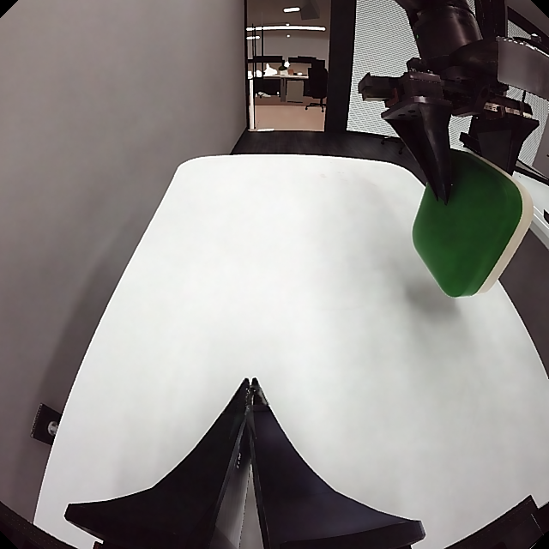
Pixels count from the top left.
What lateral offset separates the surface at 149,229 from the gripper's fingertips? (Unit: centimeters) 14.0 left
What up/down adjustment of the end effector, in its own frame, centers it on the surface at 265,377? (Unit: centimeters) 4.8 down
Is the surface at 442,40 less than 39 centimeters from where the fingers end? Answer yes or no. Yes.
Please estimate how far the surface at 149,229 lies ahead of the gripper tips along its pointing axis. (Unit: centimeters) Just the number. 22.4
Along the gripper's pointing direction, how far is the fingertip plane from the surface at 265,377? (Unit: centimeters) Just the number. 5.4
